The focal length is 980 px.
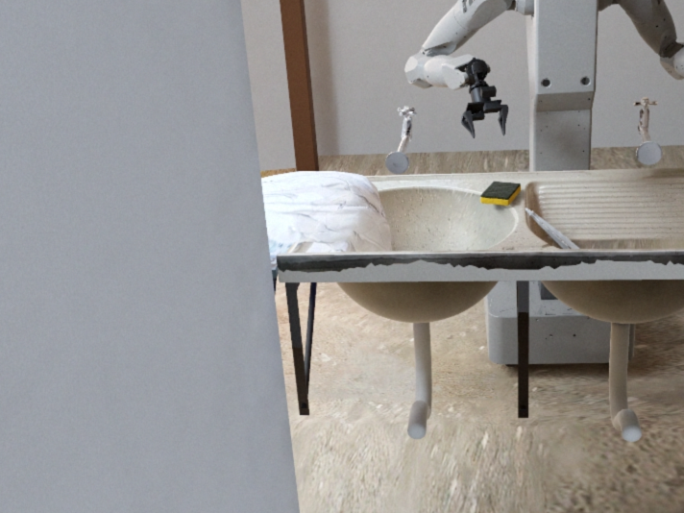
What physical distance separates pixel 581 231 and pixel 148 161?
1369mm

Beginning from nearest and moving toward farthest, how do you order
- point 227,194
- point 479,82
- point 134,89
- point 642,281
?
1. point 134,89
2. point 227,194
3. point 642,281
4. point 479,82

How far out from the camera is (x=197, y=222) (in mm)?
1651

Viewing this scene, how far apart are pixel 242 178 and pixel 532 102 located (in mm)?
1515

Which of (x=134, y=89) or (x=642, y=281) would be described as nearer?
(x=134, y=89)

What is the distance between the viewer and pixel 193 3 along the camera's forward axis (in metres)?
1.644

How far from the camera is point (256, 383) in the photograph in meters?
2.057

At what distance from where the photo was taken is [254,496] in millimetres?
2021

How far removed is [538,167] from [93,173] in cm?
224.3

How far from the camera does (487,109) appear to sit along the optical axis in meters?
2.940

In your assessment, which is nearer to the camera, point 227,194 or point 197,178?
point 197,178

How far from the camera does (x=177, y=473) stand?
5.019 feet

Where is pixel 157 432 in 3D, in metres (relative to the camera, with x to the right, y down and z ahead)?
(-0.271, 0.258, 1.440)

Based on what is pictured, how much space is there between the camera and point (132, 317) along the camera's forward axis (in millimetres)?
1345

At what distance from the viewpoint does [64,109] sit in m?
1.138

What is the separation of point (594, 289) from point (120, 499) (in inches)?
50.37

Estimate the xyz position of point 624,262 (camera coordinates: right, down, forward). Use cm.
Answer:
(60.2, 1.3, 209.4)
